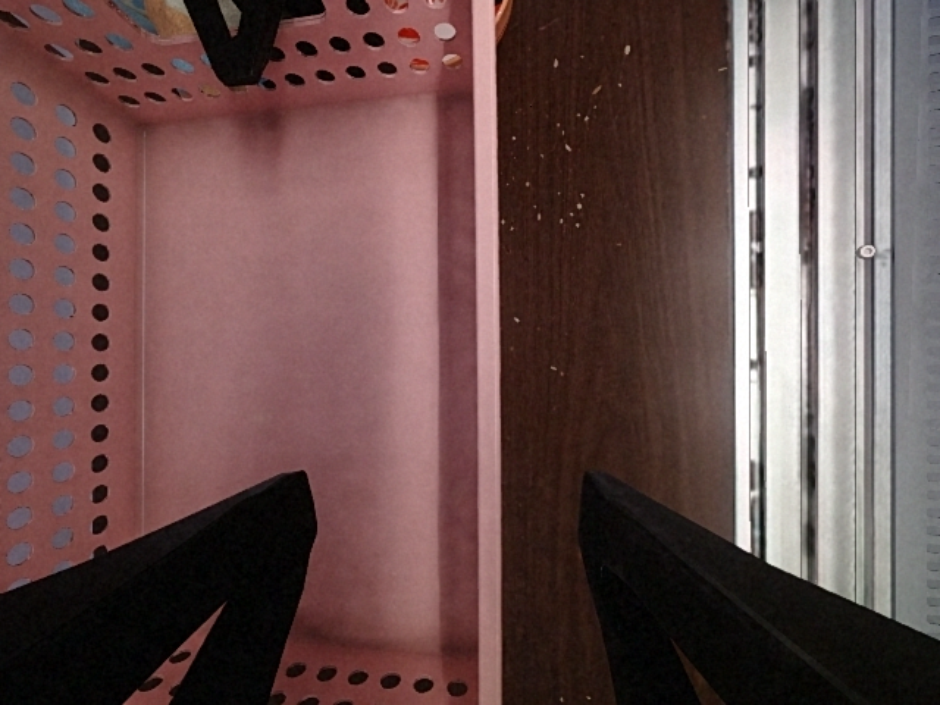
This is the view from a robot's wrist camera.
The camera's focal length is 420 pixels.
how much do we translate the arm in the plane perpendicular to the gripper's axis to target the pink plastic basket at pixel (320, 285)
Go 7.1 centimetres to the left and 1.2 centimetres up.
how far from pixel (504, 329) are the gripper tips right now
28.4 centimetres away.
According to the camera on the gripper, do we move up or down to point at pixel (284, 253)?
Up in the wrist-cam view.
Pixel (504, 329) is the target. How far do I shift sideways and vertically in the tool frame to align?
The sideways and vertical offset from the gripper's axis to pixel (504, 329) is 3.4 centimetres to the right and 5.1 centimetres down.
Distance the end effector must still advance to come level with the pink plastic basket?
Approximately 14.7 centimetres.
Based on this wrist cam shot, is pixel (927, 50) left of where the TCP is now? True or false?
False.
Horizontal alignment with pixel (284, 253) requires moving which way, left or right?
Pretty sure it's left.
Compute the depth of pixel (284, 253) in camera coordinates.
Maybe 21.6 centimetres.
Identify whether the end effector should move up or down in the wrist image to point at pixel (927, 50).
Shift up, then it points at pixel (927, 50).
